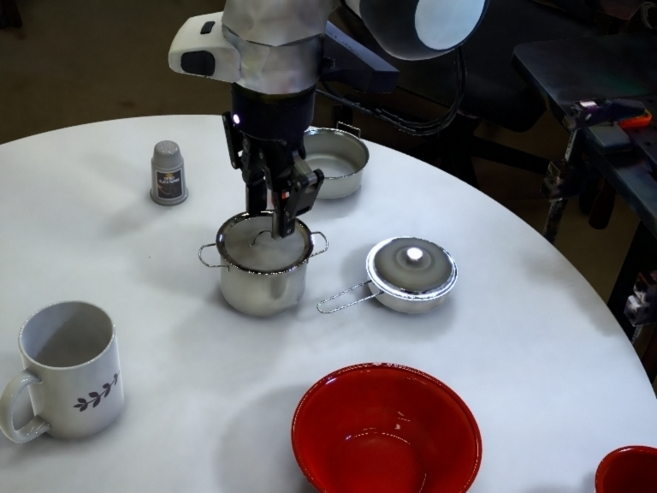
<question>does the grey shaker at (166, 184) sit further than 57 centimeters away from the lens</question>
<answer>yes</answer>
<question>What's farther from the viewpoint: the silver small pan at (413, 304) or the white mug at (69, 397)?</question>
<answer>silver small pan</answer>
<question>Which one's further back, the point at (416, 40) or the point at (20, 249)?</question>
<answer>point at (20, 249)</answer>
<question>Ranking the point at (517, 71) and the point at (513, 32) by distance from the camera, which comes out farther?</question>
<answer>point at (513, 32)</answer>
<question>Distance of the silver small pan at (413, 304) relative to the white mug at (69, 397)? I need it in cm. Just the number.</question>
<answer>36.0</answer>
